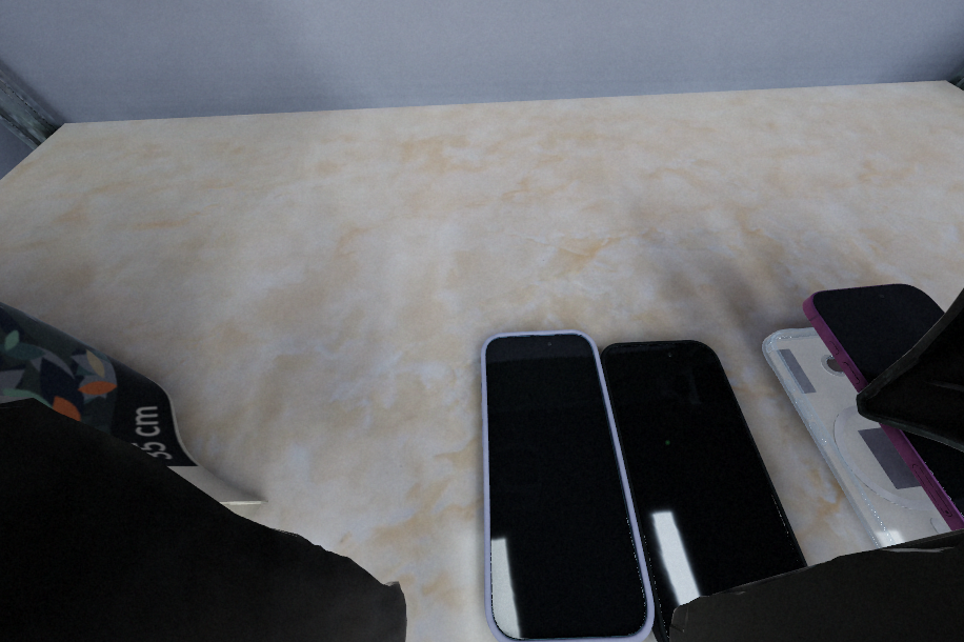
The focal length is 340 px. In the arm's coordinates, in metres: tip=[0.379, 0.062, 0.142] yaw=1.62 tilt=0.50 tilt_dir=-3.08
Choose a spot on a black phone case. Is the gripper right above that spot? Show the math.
Black phone case: at (660, 637)
Where the gripper would land: (507, 543)
Gap right in the image ≈ 0.065 m
Gap up in the image ≈ -0.032 m
Image right, in the arm's axes = (cos(yaw), sin(yaw)) = (cos(1.62), sin(1.62)) = (-0.049, 0.999)
Image up, in the arm's axes = (-sin(yaw), cos(yaw)) = (-0.999, -0.049)
Move = gap right · image right + gap up · image up = 0.065 · (-0.049, 0.999) + (-0.032) · (-0.999, -0.049) = (0.029, 0.067) m
Target = tip + move = (0.379, 0.062) + (0.029, 0.067) = (0.408, 0.129) m
Length of the move = √(0.029² + 0.067²) = 0.073 m
Lined up (within 0.02 m)? 0.073 ≥ 0.02, so no
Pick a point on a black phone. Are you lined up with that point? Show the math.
Black phone: at (555, 417)
Where the gripper would land: (507, 543)
Gap right in the image ≈ 0.029 m
Gap up in the image ≈ 0.060 m
Image right, in the arm's axes = (cos(yaw), sin(yaw)) = (cos(1.62), sin(1.62)) = (-0.049, 0.999)
Image up, in the arm's axes = (-sin(yaw), cos(yaw)) = (-0.999, -0.049)
Move = gap right · image right + gap up · image up = 0.029 · (-0.049, 0.999) + 0.060 · (-0.999, -0.049) = (-0.061, 0.026) m
Target = tip + move = (0.379, 0.062) + (-0.061, 0.026) = (0.318, 0.088) m
Length of the move = √((-0.061)² + 0.026²) = 0.066 m
Lined up (within 0.02 m)? 0.066 ≥ 0.02, so no
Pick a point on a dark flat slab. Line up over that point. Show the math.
Dark flat slab: at (713, 457)
Where the gripper would land: (507, 543)
Gap right in the image ≈ 0.112 m
Gap up in the image ≈ 0.039 m
Image right, in the arm's axes = (cos(yaw), sin(yaw)) = (cos(1.62), sin(1.62)) = (-0.049, 0.999)
Image up, in the arm's axes = (-sin(yaw), cos(yaw)) = (-0.999, -0.049)
Move = gap right · image right + gap up · image up = 0.112 · (-0.049, 0.999) + 0.039 · (-0.999, -0.049) = (-0.044, 0.110) m
Target = tip + move = (0.379, 0.062) + (-0.044, 0.110) = (0.335, 0.172) m
Length of the move = √((-0.044)² + 0.110²) = 0.118 m
Lined up before moving (within 0.02 m)? 0.118 ≥ 0.02, so no
